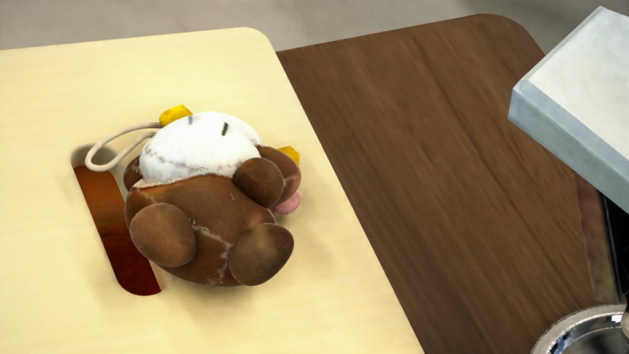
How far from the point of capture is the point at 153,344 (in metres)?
0.588

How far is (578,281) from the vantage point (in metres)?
0.799

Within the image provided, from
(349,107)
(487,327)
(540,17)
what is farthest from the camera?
(540,17)

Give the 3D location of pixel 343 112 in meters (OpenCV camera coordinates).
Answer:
(0.012, -0.026, 0.833)

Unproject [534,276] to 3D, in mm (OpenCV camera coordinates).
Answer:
(84, 38, 795)

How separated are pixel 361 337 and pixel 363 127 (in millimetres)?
232

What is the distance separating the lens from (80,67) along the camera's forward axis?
2.155 ft

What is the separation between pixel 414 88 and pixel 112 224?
192 millimetres

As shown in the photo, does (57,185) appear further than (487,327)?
No

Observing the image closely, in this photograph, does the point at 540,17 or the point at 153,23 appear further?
the point at 540,17

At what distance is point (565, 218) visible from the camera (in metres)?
0.821

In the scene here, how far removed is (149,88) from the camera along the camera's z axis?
2.157ft

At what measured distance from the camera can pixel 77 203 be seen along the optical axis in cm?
61.7

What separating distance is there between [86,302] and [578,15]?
152.9 centimetres

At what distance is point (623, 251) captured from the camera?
27.07 inches

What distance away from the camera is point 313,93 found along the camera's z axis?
0.837 metres

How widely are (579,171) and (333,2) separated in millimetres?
1443

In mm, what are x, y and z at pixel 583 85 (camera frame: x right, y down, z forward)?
(72, -25, 555)

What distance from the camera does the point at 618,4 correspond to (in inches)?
82.74

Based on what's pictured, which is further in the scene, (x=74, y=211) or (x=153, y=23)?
(x=153, y=23)

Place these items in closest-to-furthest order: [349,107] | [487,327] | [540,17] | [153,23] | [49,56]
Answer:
[49,56] < [487,327] < [349,107] < [153,23] < [540,17]

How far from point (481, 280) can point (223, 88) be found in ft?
0.548

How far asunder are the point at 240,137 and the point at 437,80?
0.886ft
